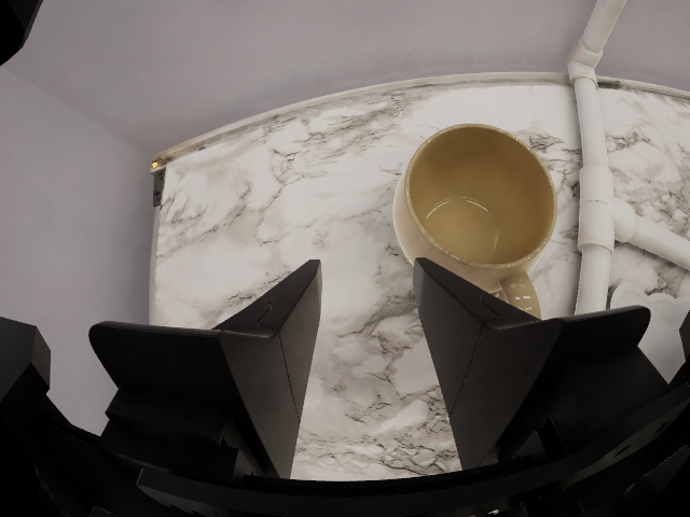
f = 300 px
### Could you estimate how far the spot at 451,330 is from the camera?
It's 7.6cm away.

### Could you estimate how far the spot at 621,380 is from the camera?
It's 3.3cm away.

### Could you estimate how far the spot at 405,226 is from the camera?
It's 16.1cm away.

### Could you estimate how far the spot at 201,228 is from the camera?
It's 28.6cm away.

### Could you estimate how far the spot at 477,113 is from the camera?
It's 25.0cm away.

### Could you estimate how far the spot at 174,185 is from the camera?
It's 31.0cm away.

